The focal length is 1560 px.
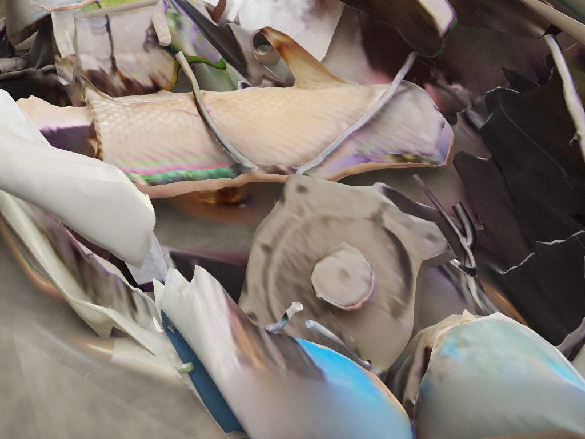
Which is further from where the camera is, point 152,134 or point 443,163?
point 443,163

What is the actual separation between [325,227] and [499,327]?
0.719 feet

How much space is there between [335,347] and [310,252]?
0.082 m

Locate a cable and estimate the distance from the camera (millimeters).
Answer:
(386,96), 1401 millimeters

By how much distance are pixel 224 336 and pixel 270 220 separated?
173 mm

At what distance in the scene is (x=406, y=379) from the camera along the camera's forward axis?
1234mm

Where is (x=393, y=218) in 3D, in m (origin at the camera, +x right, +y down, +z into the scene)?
(0.085, -0.001, 1.317)

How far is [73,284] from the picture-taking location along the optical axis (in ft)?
4.184

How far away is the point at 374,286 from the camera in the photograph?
4.176 ft

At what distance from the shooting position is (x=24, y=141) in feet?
3.710

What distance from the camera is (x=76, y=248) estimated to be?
127.0 centimetres

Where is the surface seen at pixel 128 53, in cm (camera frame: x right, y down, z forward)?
(-14.4, -14.6, 136.9)

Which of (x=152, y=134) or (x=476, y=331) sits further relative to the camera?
(x=152, y=134)

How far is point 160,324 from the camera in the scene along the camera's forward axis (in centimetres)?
127.5

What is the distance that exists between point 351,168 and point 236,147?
11.3 centimetres

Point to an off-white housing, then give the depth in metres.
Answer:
(80, 190), 1.135 metres

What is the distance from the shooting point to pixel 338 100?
1.404 metres

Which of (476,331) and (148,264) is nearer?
(476,331)

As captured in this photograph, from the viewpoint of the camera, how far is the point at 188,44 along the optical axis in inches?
55.10
